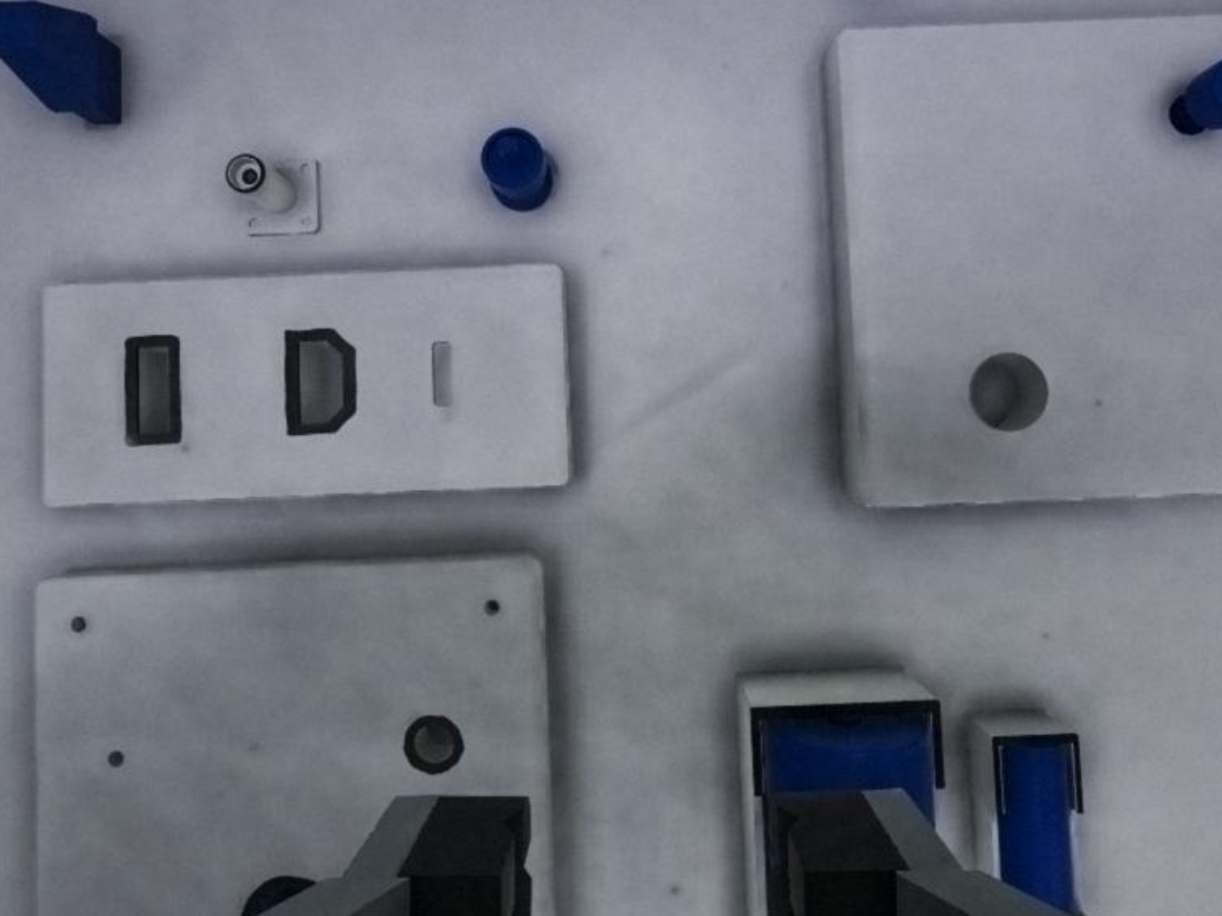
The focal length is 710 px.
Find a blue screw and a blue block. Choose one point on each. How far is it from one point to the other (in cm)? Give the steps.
Blue screw: at (1213, 88), depth ≈ 14.2 cm
Blue block: at (88, 73), depth ≈ 15.7 cm
Offset in the image plane ≈ 23.6 cm
Depth offset = 15.7 − 14.2 = 1.5 cm
Total distance = √(offset in the image plane² + depth offset²) = √(23.6² + 1.5²) = 23.6 cm
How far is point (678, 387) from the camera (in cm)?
16.7
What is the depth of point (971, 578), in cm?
16.5
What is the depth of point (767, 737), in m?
0.145
